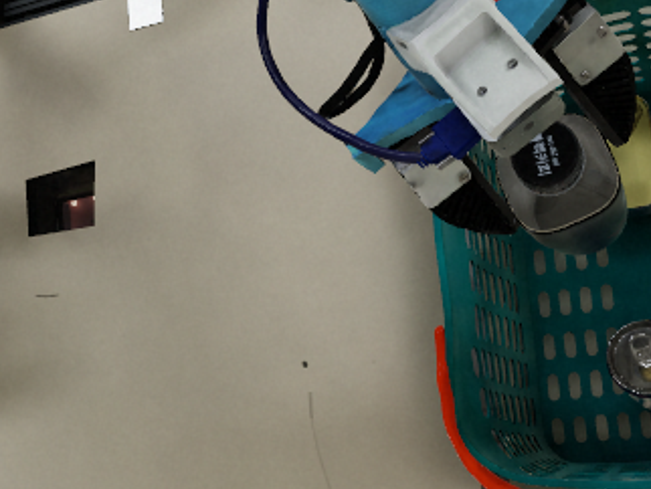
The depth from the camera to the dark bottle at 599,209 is 26.0in.
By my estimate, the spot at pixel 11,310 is 40.0in from the camera.
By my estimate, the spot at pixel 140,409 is 37.5in from the camera.
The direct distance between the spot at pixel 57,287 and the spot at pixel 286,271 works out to 8.8in.
